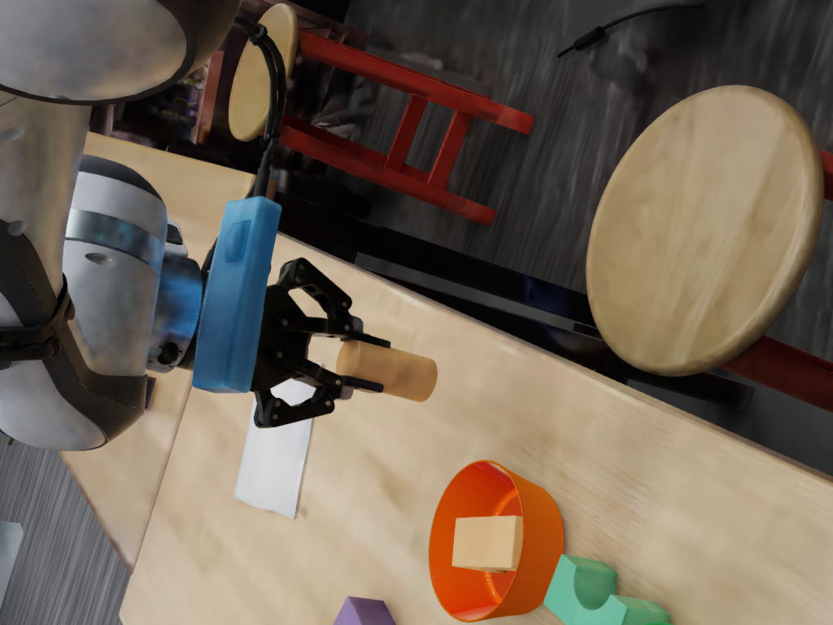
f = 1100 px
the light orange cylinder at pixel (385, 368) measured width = 3 centimeters.
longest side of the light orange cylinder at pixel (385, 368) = 8 centimeters.
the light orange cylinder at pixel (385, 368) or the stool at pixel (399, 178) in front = The light orange cylinder.
